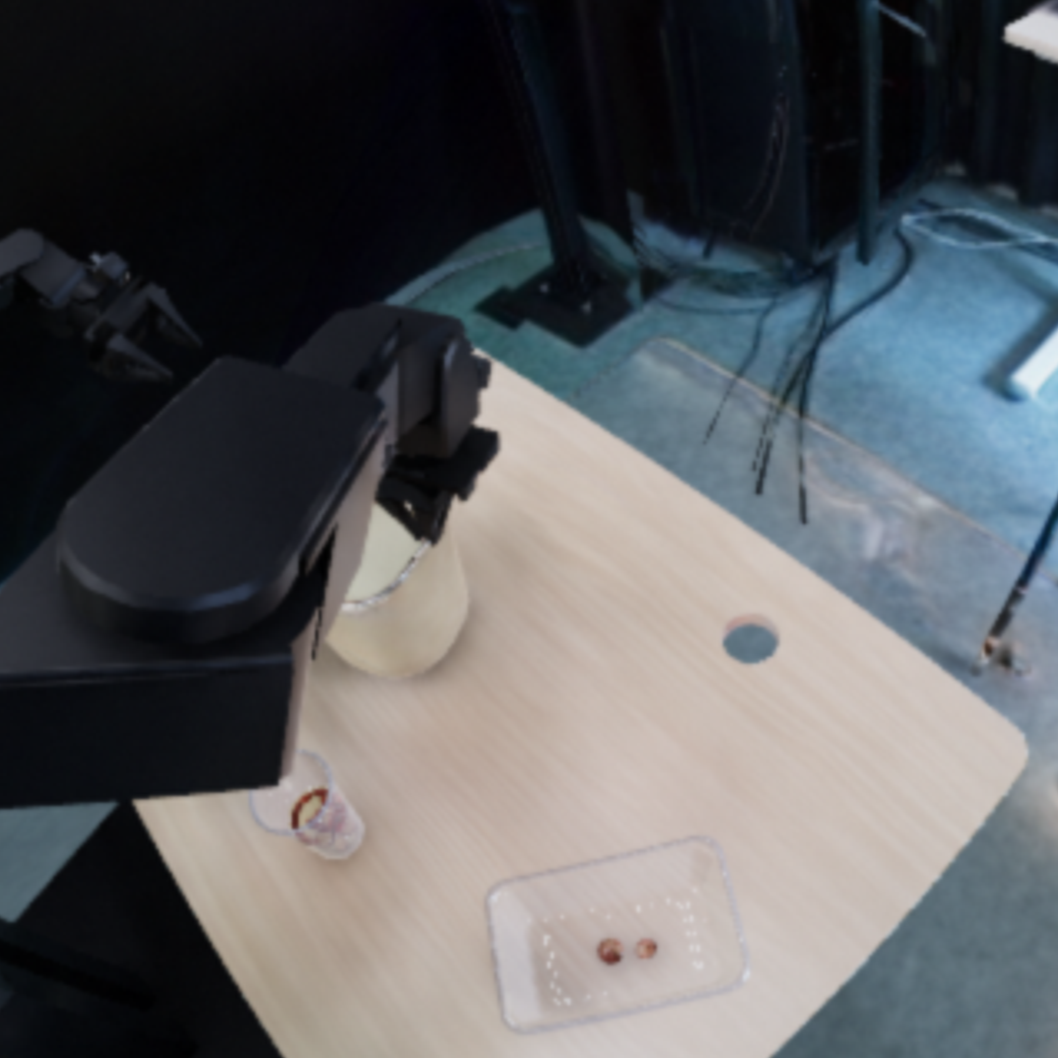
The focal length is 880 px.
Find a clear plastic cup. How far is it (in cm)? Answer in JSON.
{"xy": [300, 800], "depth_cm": 68.9}
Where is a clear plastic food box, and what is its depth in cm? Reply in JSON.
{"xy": [525, 930], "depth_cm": 62.3}
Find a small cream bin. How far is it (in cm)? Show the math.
Position in the image: (373, 638)
Edge pixels: (353, 666), (462, 574)
Size in the image = sqrt((462 - 353)^2 + (666 - 574)^2) = 143 px
Actual size ≈ 12.7 cm
Depth = focal length * actual size / size in the image = 880 * 12.7 / 143 = 78.2 cm
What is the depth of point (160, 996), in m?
1.03
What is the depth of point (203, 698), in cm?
26.6
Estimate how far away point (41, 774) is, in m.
0.26
